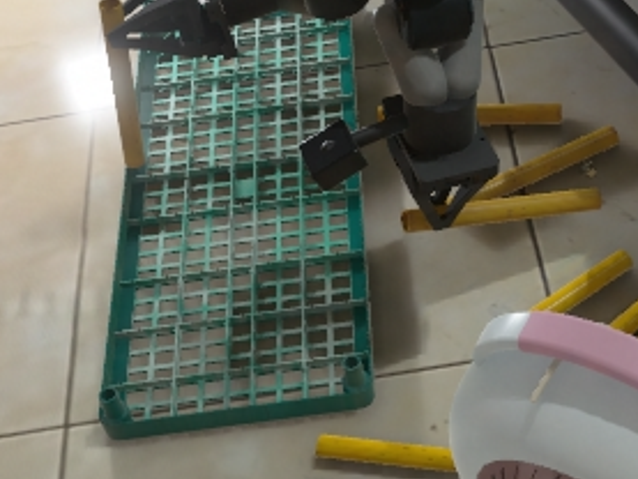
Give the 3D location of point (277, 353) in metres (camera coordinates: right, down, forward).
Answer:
(-0.035, 0.096, 1.289)

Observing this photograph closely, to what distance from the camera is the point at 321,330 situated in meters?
1.301

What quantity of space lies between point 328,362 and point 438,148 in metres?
0.225

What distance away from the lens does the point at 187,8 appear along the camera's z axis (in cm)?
127.0

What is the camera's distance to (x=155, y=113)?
1546mm

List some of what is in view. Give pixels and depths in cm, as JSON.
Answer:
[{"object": "yellow tube", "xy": [514, 206], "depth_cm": 126.2}]

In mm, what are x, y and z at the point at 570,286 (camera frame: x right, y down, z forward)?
(211, 40, 1266)

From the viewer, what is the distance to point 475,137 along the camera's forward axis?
3.846 feet

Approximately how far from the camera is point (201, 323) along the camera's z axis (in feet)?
4.339

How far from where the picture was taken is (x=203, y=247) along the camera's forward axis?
4.581 feet

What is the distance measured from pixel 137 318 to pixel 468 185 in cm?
33.9

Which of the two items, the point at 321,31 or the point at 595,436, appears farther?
the point at 321,31

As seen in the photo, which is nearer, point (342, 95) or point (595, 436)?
point (595, 436)

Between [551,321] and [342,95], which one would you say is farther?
[342,95]

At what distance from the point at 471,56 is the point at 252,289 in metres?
0.329

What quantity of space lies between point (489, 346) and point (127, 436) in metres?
0.412

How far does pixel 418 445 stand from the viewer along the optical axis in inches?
46.50

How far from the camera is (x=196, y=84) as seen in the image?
1.569 metres
